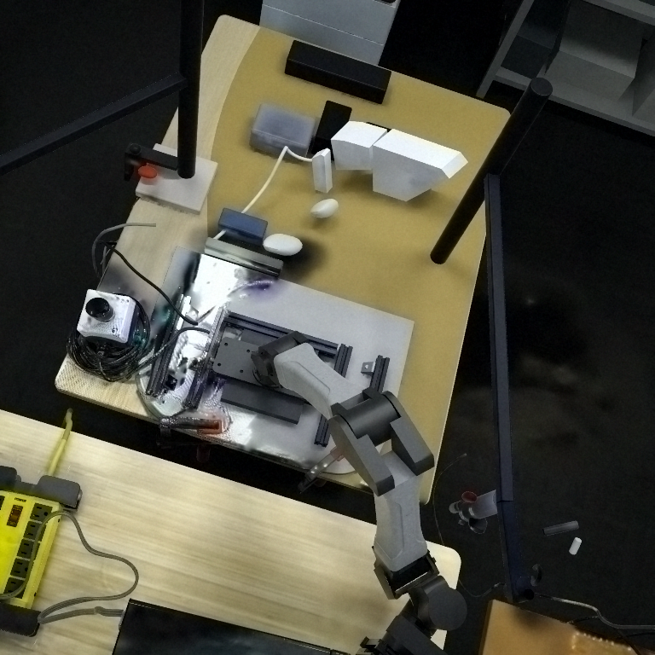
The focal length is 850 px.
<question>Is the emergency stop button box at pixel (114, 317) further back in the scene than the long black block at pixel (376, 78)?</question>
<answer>no</answer>
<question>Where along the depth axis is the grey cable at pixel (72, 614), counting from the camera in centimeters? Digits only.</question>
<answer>118</answer>
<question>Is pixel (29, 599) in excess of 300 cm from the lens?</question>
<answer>no</answer>
